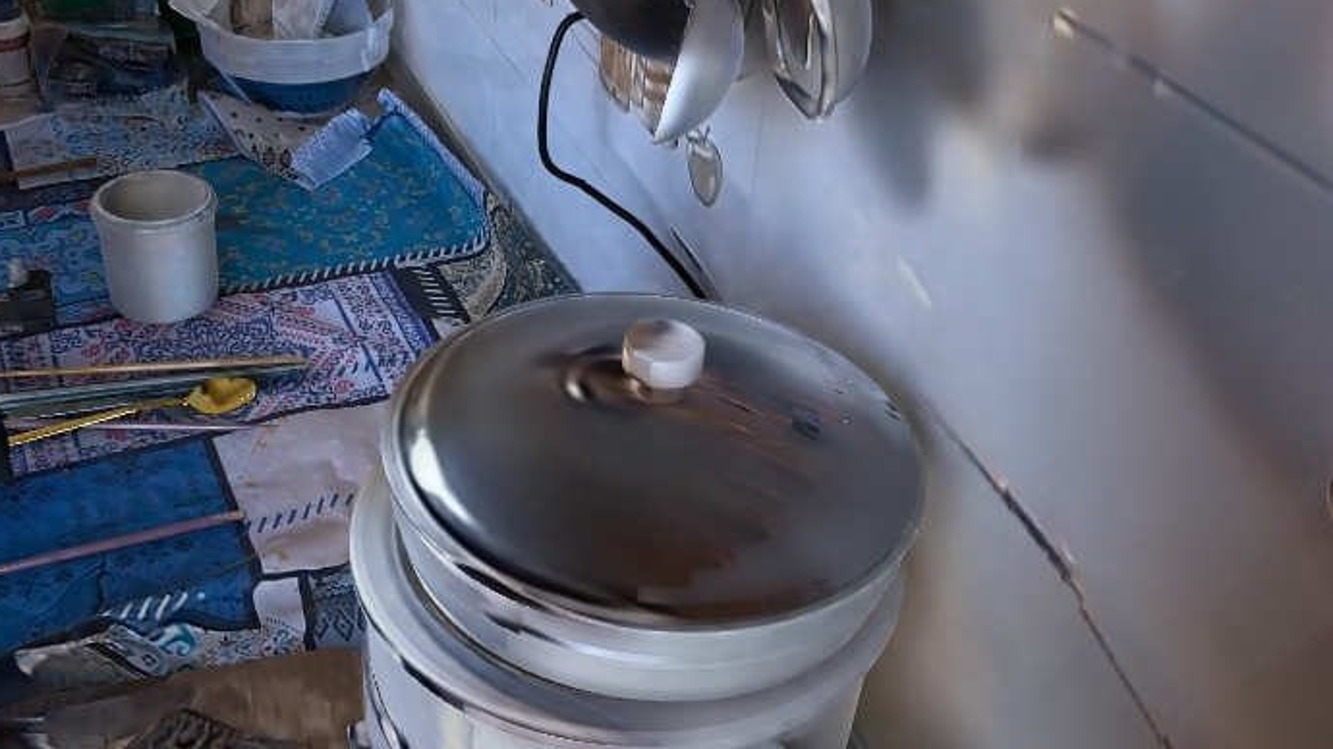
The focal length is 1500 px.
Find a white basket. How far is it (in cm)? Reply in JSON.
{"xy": [342, 55], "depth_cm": 143.3}
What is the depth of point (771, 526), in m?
0.632
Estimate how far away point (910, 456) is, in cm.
69.5
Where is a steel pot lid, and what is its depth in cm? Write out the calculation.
Location: (740, 425)
Opposite edges: (392, 458), (917, 458)
Size in the image = 917 - 392 = 525 px
Physical size: about 23.9 cm
Depth = focal length * physical size / size in the image = 1500 * 23.9 / 525 = 68.3 cm
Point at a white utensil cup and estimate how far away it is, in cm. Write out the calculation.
Location: (141, 253)
Opposite edges: (151, 170), (155, 323)
Size in the image = sqrt((155 - 151)^2 + (323 - 170)^2) = 153 px
Physical size: about 12.7 cm
Depth = focal length * physical size / size in the image = 1500 * 12.7 / 153 = 124.5 cm
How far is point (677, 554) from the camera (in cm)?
61.8
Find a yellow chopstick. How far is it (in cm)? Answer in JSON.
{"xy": [99, 367], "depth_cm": 115.2}
